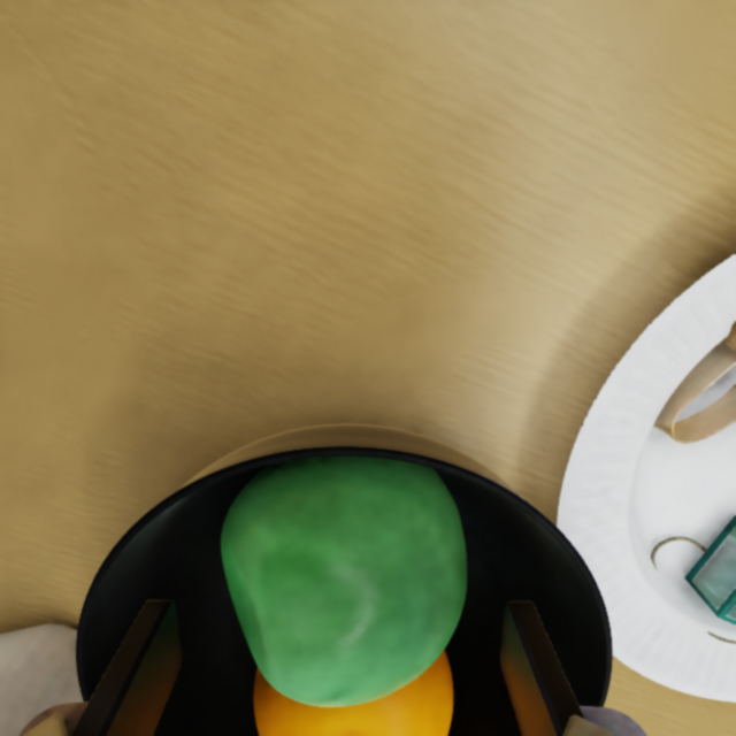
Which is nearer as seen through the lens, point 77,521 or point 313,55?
point 313,55

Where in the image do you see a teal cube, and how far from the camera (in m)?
(710, 574), 0.222 m

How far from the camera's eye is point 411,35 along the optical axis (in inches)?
6.62

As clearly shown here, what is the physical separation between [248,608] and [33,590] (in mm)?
147

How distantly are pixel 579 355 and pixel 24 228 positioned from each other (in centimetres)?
21.4

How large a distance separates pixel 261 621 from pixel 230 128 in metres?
0.155

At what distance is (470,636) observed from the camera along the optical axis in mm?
226

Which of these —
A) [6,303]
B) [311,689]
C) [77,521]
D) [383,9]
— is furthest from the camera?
[77,521]

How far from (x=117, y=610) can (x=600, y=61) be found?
0.804 feet

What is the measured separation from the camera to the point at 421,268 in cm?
19.2

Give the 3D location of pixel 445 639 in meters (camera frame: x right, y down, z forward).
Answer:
(0.022, 0.078, 0.147)

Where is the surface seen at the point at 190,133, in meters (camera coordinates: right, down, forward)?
(-0.061, -0.081, 0.177)

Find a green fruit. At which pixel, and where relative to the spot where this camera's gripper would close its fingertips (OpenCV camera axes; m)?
[323, 616], offset (-0.004, -0.005, -0.023)

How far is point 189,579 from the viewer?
0.210 metres

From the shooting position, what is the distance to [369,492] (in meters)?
0.138

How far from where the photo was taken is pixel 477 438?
8.43 inches

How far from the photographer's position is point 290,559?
0.129 m

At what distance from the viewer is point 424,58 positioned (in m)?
0.170

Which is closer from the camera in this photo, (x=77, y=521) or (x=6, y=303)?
(x=6, y=303)
